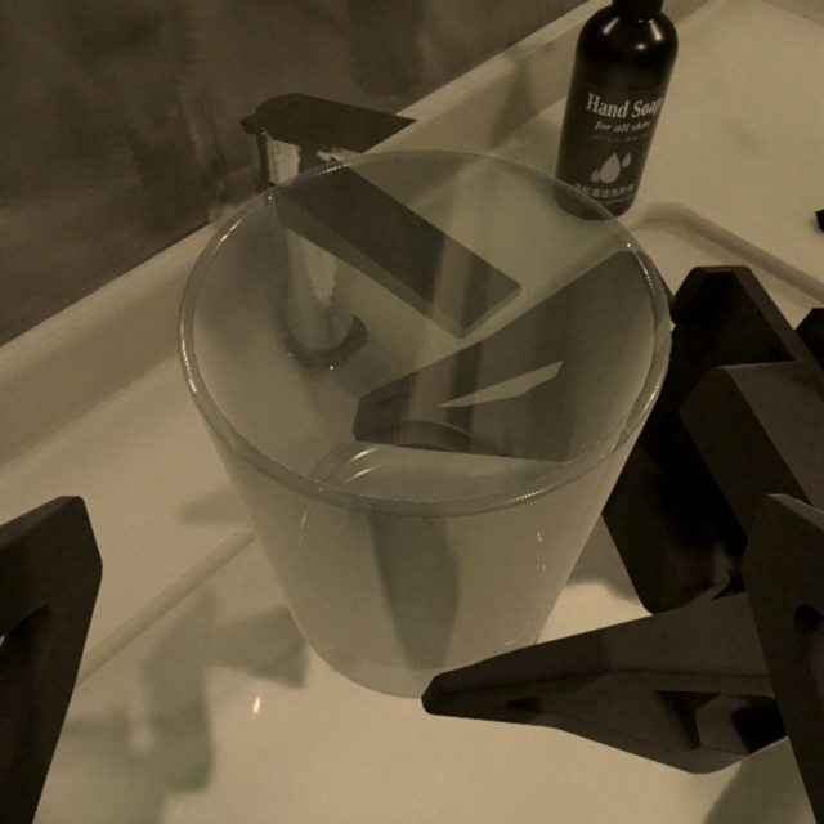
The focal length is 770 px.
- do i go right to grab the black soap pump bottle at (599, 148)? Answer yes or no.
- yes
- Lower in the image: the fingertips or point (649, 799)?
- point (649, 799)
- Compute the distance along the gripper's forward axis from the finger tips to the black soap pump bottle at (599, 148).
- 41.9cm
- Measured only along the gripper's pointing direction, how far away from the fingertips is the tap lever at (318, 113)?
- 27.2cm
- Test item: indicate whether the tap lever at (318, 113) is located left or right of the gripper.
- left
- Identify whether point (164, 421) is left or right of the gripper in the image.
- left
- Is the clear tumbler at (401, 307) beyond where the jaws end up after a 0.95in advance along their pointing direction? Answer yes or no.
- yes
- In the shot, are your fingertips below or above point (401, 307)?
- below
